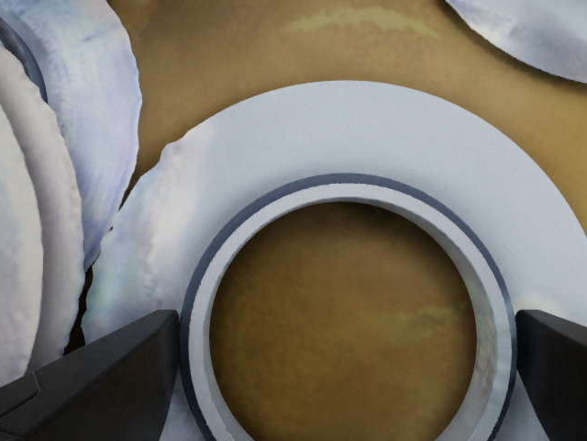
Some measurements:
- Range to the spot at (420, 81)? Tell me briefly.
- Approximately 12.3 centimeters.
- depth of the spot at (326, 150)
Tell me briefly.
- Roughly 11.5 centimeters.
- Let me check the distance from the spot at (330, 379) to the spot at (392, 365). Tell me briefly.
- They're about 1.4 centimeters apart.
- How far back from the lens is the spot at (330, 379)? Tell me briefly.
- It's roughly 11.6 centimeters from the lens.
